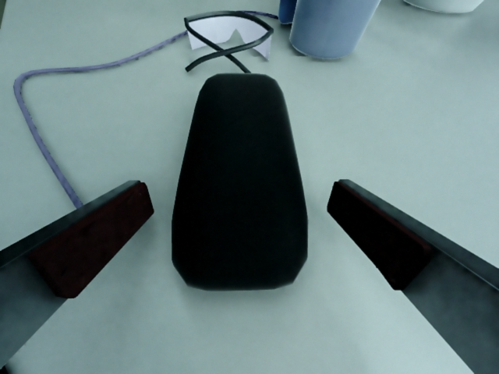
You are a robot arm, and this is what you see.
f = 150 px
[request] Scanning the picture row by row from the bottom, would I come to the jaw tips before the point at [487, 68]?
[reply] Yep.
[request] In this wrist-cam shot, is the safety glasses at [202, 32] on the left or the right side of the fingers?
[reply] left
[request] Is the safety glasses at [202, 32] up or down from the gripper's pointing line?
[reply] It's up.
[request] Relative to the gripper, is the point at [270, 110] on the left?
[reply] Nope
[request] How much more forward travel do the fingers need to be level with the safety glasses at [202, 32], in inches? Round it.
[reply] About 6 inches.
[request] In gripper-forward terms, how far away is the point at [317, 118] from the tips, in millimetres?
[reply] The point at [317, 118]: 68 millimetres.
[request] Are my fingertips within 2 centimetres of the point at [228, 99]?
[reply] Nope
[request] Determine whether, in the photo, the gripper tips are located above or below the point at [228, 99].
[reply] The gripper tips appear below the point at [228, 99] in the photo.
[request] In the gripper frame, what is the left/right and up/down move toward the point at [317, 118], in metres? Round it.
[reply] The gripper should go 0.06 metres right and 0.03 metres up.
